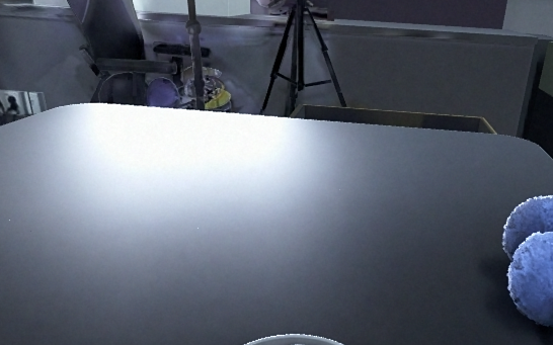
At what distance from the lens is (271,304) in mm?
290

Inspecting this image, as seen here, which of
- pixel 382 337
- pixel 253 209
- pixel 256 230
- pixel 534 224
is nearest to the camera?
pixel 382 337

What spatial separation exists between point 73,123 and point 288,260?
0.450 m

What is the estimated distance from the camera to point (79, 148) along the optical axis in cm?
58.0

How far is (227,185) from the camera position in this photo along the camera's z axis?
18.68 inches

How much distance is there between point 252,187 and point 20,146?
0.286 m

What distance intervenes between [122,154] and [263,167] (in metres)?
0.159

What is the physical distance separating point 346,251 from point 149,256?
14.0 cm

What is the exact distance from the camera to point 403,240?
36.6 cm

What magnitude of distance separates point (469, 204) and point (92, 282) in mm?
319

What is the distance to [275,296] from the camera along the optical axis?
0.297 meters

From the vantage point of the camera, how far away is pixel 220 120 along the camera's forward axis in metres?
0.710

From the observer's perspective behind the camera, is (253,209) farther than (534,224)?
Yes

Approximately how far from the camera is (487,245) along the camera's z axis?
0.357 m

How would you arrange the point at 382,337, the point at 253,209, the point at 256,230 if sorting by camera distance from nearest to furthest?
the point at 382,337
the point at 256,230
the point at 253,209

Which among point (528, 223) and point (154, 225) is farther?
point (154, 225)

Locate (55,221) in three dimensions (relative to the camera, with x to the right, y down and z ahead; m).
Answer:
(-0.170, 0.040, 0.401)

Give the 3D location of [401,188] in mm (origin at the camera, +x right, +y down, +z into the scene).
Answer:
(125, 17, 469)

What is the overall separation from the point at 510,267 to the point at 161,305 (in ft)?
0.688

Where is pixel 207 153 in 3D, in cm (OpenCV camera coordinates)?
(-7.6, -2.0, 56.9)

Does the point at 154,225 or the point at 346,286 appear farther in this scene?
the point at 154,225

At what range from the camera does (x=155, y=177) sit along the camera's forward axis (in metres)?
0.494

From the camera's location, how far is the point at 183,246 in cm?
36.0
